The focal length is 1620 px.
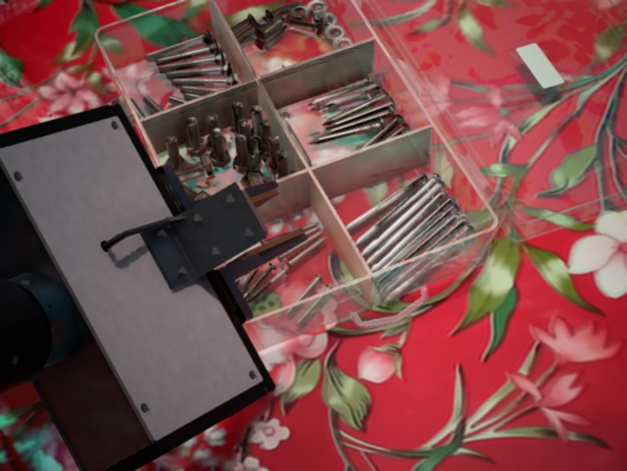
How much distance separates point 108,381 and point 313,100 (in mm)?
351

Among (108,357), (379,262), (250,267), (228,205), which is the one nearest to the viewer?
(108,357)

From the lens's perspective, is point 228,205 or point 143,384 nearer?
point 143,384

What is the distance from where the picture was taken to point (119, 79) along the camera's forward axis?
92.3cm

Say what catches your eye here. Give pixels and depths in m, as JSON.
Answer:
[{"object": "long silver nail", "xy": [396, 194], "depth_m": 0.897}, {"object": "metal fastener", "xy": [383, 135], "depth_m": 0.924}]

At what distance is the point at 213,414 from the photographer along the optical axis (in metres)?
0.656

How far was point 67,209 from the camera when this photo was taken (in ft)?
2.124

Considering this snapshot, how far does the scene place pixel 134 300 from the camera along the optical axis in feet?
2.140

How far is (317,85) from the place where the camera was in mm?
946

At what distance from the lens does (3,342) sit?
593mm

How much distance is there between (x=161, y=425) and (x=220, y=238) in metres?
0.090

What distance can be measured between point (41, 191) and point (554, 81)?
391mm

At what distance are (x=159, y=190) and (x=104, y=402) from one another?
0.343 ft

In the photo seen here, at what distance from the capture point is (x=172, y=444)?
63.2 cm

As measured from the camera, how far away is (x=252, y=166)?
0.911 m

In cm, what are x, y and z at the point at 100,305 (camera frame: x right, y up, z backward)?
(-8.4, -2.8, -63.7)

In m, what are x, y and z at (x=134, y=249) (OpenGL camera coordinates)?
(-0.074, -0.006, -0.666)

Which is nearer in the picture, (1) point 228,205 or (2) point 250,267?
(1) point 228,205
